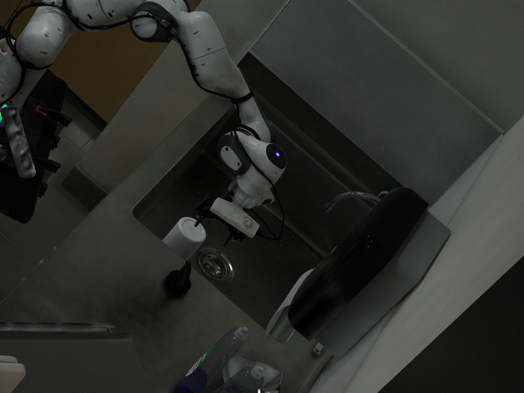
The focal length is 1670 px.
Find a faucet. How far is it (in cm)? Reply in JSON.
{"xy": [360, 195], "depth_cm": 469.1}
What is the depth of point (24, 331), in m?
4.065
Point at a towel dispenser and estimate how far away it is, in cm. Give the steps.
Location: (339, 311)
Edge pixels: (304, 338), (428, 211)
Span in the image = √((428 - 304)² + (338 - 211)²) = 177 px
Real span ≈ 45.4 cm
Distance from the camera = focal length × real span / span in the image = 1670 × 45.4 / 177 = 428.4 cm
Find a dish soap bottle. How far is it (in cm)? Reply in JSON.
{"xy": [192, 383], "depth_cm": 417.6}
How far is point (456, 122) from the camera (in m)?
5.024
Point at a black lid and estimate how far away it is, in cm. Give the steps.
Location: (177, 283)
Edge pixels: (170, 290), (191, 270)
Span in the image = √((191 - 170)² + (290 - 270)²) = 29 px
Real span ≈ 7.8 cm
Distance from the camera = focal length × real span / span in the image = 1670 × 7.8 / 29 = 449.2 cm
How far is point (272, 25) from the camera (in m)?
5.114
